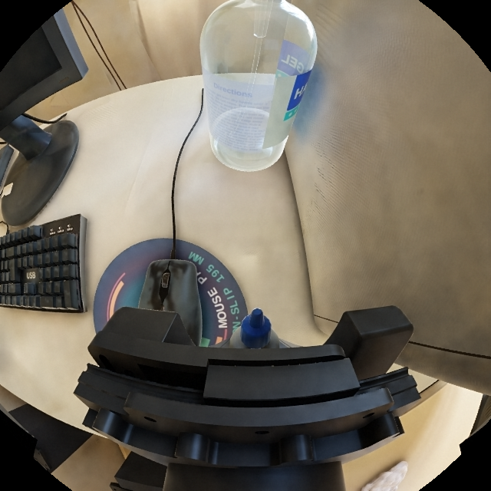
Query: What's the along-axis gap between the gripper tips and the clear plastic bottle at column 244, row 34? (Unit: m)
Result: About 0.022 metres.
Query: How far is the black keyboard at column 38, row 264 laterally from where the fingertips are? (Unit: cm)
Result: Left 28.7 centimetres.
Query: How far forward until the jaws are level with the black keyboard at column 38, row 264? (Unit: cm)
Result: About 4.1 centimetres.
